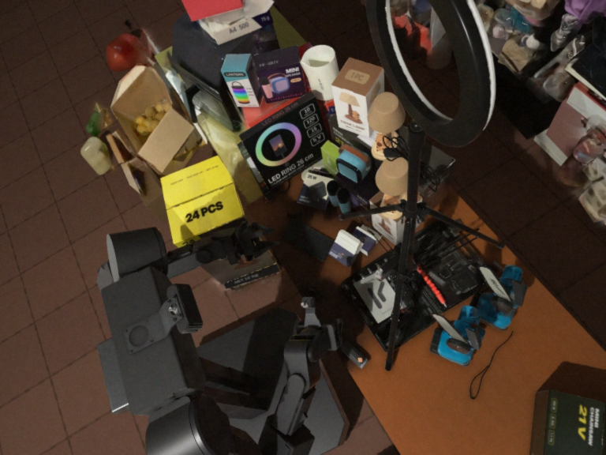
Which object has the greater depth, the black ring light stand @ <469, 128> or the black ring light box @ <285, 151>?
(1) the black ring light box (2) the black ring light stand
Answer:
(1)
Which object has the greater depth, the cardboard box @ <173, 140> or pixel <150, 263>?
(1) the cardboard box @ <173, 140> (2) pixel <150, 263>
Answer:
(1)
Which object has the greater depth, pixel <380, 69> or pixel <388, 63>?
(1) pixel <388, 63> (2) pixel <380, 69>
Answer:
(2)
Which object has the greater depth, pixel <451, 266> or pixel <227, 174>?
(1) pixel <227, 174> (2) pixel <451, 266>
Answer:
(1)
Which object has the greater depth, pixel <257, 407> or the purple box @ <285, 80>?
(1) pixel <257, 407> (2) the purple box @ <285, 80>
Answer:
(1)
Find the depth of pixel <547, 314>.
(1) 1.25 m (2) 6.89 m (3) 3.90 m (4) 2.21 m
Answer:
(1)
